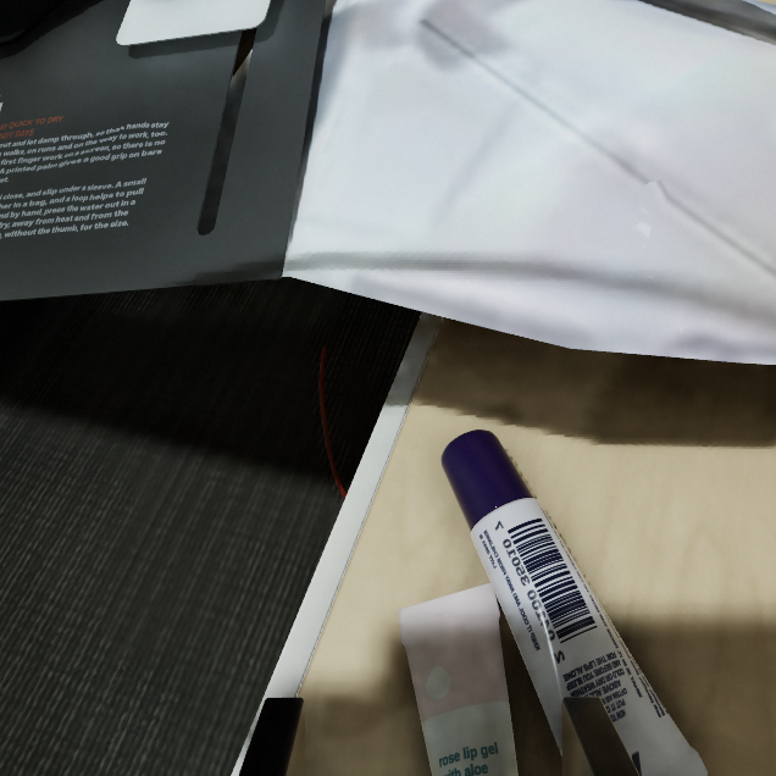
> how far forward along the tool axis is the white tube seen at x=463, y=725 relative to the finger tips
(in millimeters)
Roughly 6 millimeters.
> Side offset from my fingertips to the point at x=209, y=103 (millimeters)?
Left: 48 millimeters.
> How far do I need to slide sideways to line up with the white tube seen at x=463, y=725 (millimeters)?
Right: 6 millimeters.
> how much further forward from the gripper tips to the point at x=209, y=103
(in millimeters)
Roughly 16 millimeters.
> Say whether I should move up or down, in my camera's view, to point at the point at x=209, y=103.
Up.
